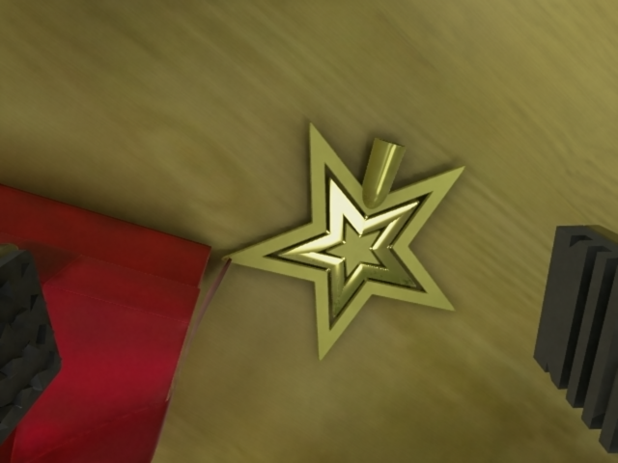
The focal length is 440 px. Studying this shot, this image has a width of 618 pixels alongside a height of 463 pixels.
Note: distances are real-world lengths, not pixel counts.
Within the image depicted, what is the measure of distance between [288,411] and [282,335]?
5.7cm

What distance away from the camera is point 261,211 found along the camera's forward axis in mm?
262

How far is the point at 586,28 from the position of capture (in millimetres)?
254

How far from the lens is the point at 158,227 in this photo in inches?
10.18

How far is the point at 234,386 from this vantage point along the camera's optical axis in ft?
0.952

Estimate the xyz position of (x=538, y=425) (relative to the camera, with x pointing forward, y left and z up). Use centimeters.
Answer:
(32.4, -16.8, -14.3)

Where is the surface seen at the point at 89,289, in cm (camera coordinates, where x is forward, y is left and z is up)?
(16.5, 8.2, -2.2)

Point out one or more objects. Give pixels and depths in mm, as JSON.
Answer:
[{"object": "gold star ornament", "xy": [371, 193], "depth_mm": 251}]

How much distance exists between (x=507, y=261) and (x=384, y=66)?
5.81 inches

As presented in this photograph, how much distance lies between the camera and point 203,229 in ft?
0.858

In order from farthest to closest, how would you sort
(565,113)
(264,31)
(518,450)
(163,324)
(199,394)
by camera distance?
(518,450), (199,394), (565,113), (264,31), (163,324)

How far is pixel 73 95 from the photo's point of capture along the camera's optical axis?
0.775ft

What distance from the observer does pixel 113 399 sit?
0.563 ft

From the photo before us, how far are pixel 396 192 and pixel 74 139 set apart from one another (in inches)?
7.17

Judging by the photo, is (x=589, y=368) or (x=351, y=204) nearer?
(x=589, y=368)

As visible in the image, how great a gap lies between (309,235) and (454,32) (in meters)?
0.141

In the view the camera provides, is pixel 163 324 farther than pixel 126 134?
No

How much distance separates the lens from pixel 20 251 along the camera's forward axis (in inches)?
2.62
